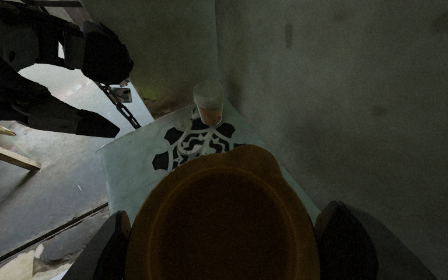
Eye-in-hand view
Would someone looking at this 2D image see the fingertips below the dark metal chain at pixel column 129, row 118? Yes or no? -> yes
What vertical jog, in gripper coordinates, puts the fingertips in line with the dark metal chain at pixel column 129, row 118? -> 4.8 cm down
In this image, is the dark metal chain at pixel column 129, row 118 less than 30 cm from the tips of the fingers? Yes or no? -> no
